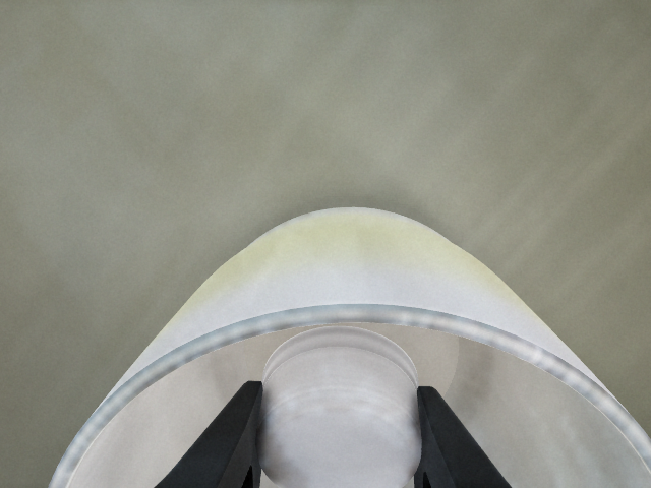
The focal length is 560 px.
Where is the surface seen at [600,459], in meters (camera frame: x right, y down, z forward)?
(0.047, 0.037, 0.096)

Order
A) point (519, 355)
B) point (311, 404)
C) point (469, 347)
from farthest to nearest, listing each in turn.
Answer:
1. point (469, 347)
2. point (311, 404)
3. point (519, 355)

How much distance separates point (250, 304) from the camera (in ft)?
0.23

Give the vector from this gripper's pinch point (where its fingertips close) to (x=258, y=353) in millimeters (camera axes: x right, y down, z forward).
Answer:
(-21, -1, 48)

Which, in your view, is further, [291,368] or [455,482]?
[291,368]

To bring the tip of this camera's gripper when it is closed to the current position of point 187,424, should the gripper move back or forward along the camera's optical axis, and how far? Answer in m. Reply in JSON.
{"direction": "forward", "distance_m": 0.030}

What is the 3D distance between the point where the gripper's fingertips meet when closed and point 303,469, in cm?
1.4

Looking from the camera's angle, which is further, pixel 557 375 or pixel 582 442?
pixel 582 442

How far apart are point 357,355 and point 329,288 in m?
0.03

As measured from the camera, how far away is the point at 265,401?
100 mm

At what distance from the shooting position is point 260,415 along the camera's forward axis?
0.328 feet

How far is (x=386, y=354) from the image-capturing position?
10.2 cm

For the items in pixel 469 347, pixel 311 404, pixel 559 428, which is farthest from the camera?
pixel 469 347

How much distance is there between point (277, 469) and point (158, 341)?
36 mm

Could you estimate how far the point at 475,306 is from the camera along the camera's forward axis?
71 millimetres

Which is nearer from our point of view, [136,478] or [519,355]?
[519,355]

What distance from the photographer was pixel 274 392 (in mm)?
98

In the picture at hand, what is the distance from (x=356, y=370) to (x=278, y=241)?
2.9 centimetres

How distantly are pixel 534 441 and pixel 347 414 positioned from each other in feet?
0.19

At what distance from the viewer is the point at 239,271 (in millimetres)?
94

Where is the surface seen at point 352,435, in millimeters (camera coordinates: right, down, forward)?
(5, 32, 95)

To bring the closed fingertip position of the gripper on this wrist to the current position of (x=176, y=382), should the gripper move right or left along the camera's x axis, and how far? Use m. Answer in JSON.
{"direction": "left", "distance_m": 0.038}

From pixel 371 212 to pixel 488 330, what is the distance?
73mm

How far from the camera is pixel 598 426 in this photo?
9.1 cm

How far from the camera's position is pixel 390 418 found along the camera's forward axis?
0.302ft

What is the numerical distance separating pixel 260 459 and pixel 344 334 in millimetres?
26

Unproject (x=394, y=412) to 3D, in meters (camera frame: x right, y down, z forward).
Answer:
(0.011, 0.028, 0.092)
